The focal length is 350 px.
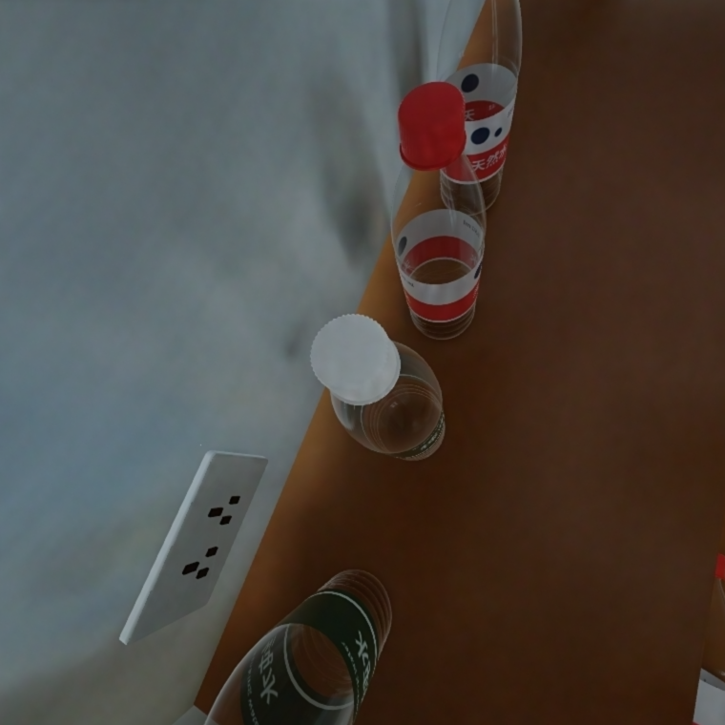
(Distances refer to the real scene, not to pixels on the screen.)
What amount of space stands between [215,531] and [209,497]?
3.6 cm

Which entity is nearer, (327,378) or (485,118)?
(327,378)

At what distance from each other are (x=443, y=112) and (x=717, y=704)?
487 mm

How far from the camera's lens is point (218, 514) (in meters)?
0.25

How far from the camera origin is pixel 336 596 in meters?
0.23

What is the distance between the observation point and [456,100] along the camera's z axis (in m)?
0.15

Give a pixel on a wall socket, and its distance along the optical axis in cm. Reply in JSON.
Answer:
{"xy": [163, 589], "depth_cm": 21.9}

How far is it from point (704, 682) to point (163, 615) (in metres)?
0.43

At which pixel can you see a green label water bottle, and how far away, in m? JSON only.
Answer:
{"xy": [318, 668], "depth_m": 0.163}

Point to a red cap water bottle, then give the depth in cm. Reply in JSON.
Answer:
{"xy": [433, 258], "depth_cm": 21.9}

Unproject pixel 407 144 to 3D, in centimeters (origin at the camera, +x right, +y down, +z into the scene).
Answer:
(2.2, -10.3, 16.6)

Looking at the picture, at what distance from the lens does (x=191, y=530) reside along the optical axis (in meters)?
0.23

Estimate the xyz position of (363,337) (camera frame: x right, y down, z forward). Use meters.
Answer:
(0.001, -0.009, 0.127)

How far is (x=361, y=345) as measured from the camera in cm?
12.7

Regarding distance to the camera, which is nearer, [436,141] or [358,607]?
[436,141]

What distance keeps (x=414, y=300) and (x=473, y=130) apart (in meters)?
0.15

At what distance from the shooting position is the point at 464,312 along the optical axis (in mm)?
300

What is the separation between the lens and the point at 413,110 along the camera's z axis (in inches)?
6.25

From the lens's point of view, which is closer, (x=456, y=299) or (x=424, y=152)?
(x=424, y=152)

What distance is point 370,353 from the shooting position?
12.5 cm
